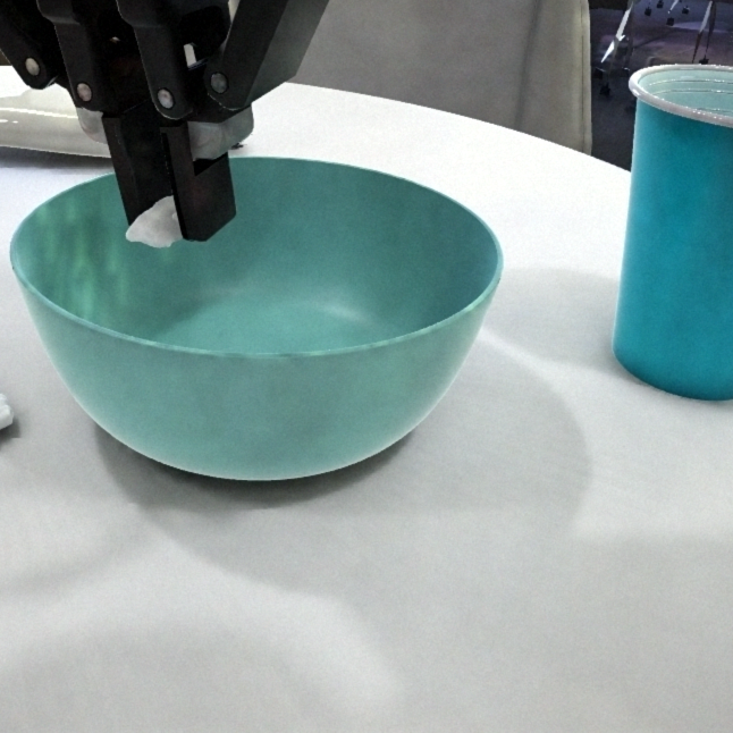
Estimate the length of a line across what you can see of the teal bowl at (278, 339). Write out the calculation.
Actual size ≈ 13.6 cm
Edge pixels: (30, 317), (485, 317)
Size in pixels = 485 - 30 = 455 px
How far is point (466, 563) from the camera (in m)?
0.257
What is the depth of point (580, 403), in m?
0.338
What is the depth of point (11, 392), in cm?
32.5
